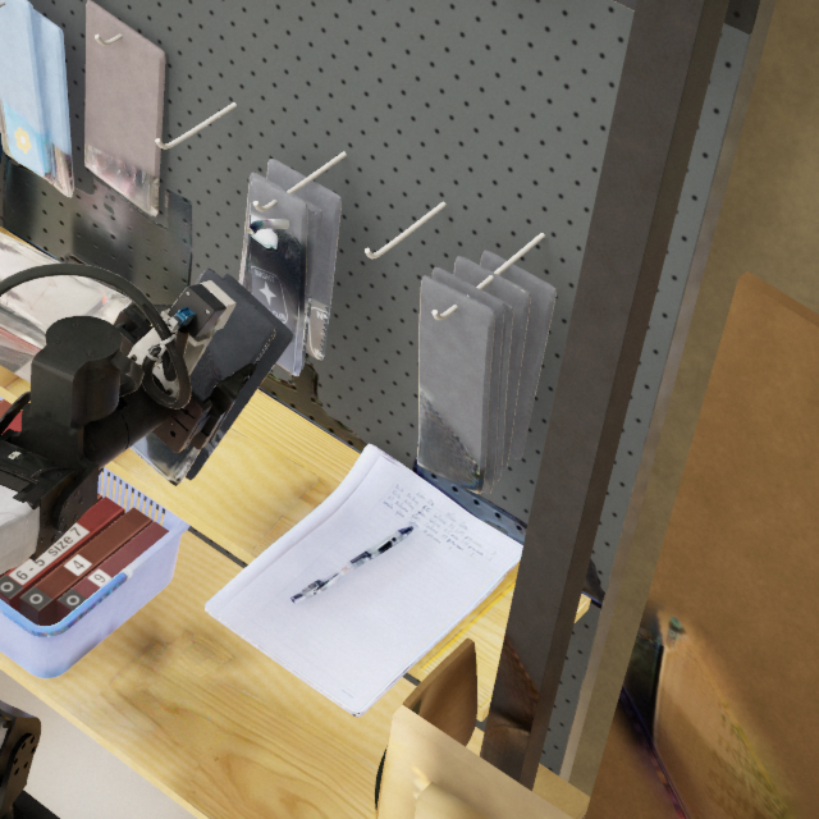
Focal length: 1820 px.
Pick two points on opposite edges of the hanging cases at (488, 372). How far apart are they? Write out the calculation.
Actual span ≈ 10.7 cm
Endpoints: (418, 358), (537, 383)
Span in pixels = √((537 − 418)² + (383 − 358)²) = 122 px
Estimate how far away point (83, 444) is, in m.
1.384
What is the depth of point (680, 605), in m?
1.596
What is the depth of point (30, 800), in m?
1.541
